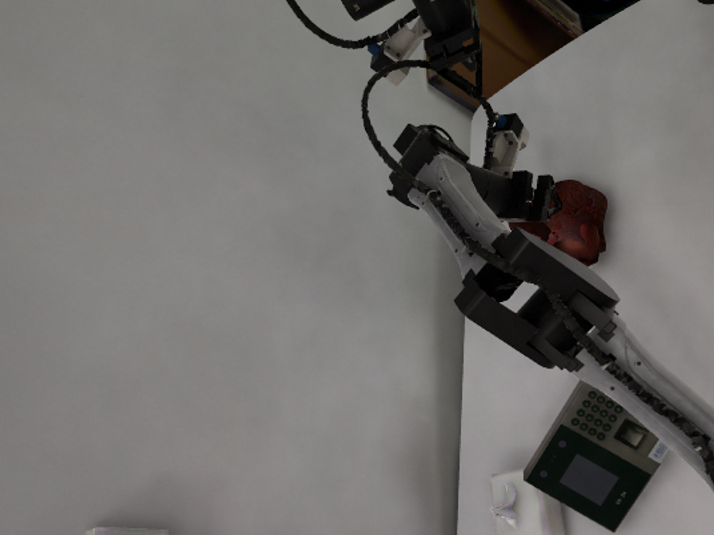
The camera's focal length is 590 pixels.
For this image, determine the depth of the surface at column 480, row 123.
1199 millimetres
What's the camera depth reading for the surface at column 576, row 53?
1046 millimetres
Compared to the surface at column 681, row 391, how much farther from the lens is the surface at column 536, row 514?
273 millimetres
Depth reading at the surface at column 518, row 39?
1829 millimetres
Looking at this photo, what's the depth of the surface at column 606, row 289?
535 millimetres
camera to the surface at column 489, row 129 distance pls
808 millimetres
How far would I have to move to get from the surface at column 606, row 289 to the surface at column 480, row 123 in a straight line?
733 millimetres
